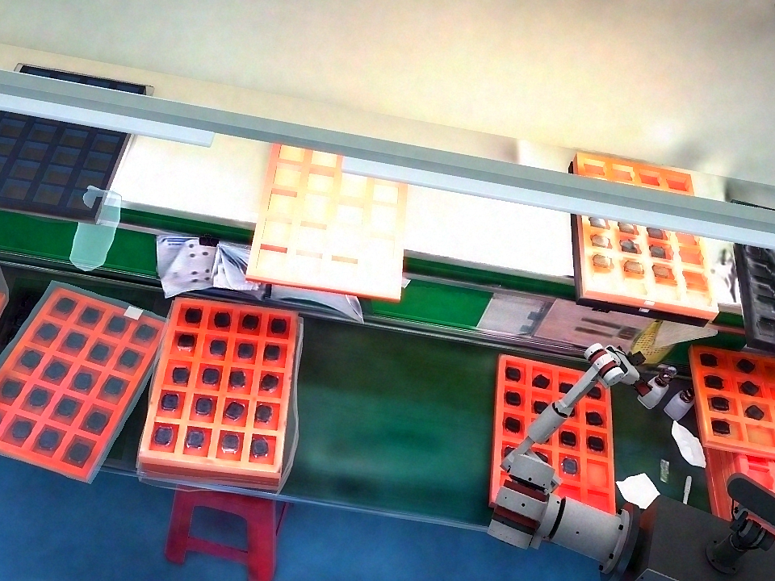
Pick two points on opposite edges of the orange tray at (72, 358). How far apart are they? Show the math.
Physical span ≈ 51.7 cm
Edges: (18, 460), (110, 297)
Span in pixels = sqrt((110 - 18)^2 + (460 - 297)^2) = 187 px
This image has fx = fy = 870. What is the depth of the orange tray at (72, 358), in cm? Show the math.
Depth = focal length * physical span / span in pixels = 870 * 51.7 / 187 = 240.5 cm
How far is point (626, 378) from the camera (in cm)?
211.0
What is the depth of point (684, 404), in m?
2.529
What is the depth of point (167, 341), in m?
2.316
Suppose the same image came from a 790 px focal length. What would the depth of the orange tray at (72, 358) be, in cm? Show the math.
Depth = focal length * physical span / span in pixels = 790 * 51.7 / 187 = 218.4 cm
